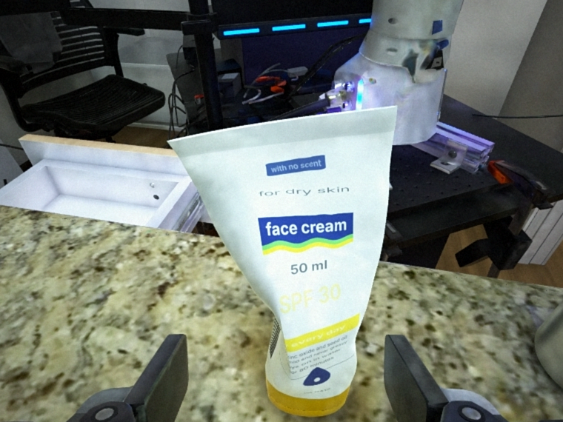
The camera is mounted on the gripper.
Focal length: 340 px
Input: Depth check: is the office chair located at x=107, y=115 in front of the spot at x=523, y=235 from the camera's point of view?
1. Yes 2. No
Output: 2.
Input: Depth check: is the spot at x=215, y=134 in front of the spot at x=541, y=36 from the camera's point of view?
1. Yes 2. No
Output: 1.
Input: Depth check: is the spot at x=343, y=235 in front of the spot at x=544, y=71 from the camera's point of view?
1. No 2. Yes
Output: 2.
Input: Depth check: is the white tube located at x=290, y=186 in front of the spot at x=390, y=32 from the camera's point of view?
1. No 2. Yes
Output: 2.
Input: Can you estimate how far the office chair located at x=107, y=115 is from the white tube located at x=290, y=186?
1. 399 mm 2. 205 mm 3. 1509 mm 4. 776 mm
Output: 3.
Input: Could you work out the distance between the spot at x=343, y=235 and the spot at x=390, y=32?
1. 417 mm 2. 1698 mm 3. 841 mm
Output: 1.
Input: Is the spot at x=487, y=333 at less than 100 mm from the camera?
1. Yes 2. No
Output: 2.
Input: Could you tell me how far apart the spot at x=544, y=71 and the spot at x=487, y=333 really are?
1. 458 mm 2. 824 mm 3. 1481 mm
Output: 3.
